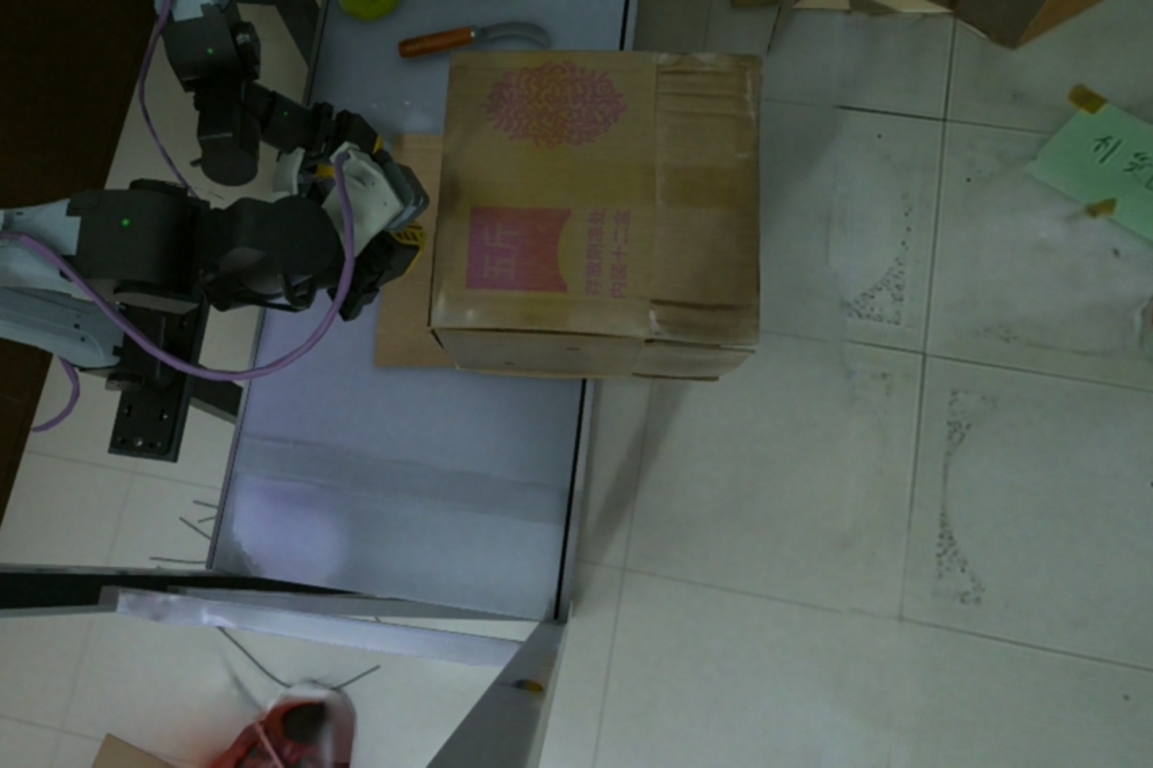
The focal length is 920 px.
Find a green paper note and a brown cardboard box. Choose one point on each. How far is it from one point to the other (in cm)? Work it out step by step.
Green paper note: at (1114, 163), depth: about 183.4 cm
Brown cardboard box: at (602, 273), depth: about 85.7 cm
Difference in the image plane: about 118.3 cm
Depth difference = 183.4 - 85.7 = 97.7 cm
Total distance = sqrt(difference in the image plane^2 + depth difference^2) = sqrt(118.3^2 + 97.7^2) = 153.4 cm
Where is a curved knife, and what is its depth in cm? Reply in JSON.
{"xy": [463, 38], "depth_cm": 114.2}
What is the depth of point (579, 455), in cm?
101.9
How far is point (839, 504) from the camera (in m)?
1.730
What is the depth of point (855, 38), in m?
1.961
